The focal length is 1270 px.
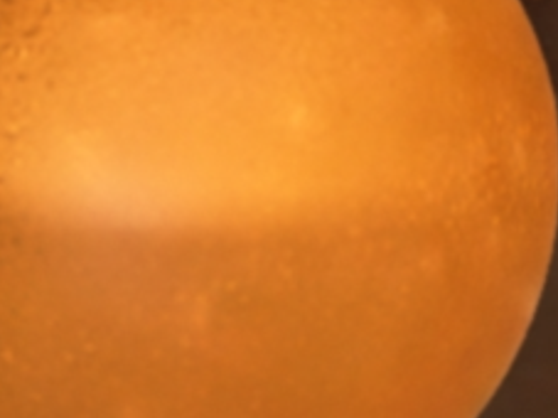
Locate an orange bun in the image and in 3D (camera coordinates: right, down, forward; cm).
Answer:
(121, 153), at (-1.7, -0.6, 13.6)

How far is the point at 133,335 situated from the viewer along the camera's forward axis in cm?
13.9

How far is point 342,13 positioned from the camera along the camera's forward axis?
0.142 m

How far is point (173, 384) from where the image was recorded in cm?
14.2

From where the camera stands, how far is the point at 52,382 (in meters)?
0.143

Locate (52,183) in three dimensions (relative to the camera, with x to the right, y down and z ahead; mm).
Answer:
(-25, -3, 137)

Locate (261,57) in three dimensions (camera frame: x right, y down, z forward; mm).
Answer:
(-2, -16, 138)

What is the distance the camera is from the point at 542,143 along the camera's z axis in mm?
159

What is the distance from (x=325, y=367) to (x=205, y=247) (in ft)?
0.066

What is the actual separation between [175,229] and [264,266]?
0.034ft

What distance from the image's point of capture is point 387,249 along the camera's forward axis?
14.3cm

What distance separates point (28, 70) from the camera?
0.453ft

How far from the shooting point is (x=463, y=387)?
158 mm
